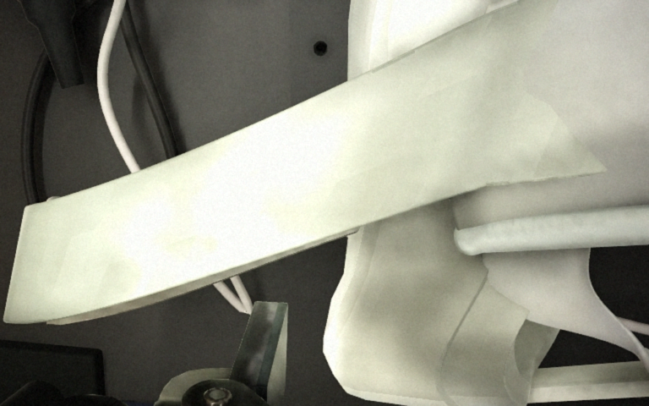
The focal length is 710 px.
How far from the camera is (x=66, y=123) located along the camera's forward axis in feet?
1.075

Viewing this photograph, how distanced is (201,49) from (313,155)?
0.142 metres

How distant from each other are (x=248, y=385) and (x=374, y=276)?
0.273 ft

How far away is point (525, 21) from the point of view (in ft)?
0.551

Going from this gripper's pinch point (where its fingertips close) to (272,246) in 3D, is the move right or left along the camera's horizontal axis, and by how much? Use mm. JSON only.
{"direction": "left", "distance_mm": 48}

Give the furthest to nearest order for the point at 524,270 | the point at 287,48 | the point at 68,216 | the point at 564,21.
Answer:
the point at 287,48 > the point at 68,216 > the point at 524,270 > the point at 564,21

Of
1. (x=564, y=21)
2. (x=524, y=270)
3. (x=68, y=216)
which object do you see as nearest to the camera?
(x=564, y=21)

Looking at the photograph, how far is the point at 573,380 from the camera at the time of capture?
0.734 feet

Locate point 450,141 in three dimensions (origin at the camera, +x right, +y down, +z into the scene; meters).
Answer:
(0.031, -0.015, 0.178)

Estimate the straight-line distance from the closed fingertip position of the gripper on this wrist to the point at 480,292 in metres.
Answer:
0.029

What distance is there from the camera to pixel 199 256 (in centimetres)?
19.9

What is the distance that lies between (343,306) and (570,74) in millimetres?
89

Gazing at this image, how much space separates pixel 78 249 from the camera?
21.5 cm

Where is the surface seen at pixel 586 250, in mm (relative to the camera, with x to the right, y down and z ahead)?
(66, 12, 179)

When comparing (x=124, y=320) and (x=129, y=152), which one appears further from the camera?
(x=124, y=320)

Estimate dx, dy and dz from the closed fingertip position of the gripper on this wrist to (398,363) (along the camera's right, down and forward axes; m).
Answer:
(-0.013, 0.016, 0.032)

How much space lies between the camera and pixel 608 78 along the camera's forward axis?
0.529ft

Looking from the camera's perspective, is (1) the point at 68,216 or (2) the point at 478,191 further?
(1) the point at 68,216

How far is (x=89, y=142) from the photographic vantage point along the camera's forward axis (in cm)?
32.8

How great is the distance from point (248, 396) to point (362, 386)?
10.0 centimetres

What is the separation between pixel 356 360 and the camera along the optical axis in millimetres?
206

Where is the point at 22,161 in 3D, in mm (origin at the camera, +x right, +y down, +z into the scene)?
(-139, -19, 327)

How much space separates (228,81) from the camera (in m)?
0.308

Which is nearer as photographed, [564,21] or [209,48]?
[564,21]

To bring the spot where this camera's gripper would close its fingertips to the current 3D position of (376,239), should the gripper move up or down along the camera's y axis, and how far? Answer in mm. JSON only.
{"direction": "up", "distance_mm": 19}

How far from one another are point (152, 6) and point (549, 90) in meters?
0.197

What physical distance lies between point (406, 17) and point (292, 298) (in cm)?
17.5
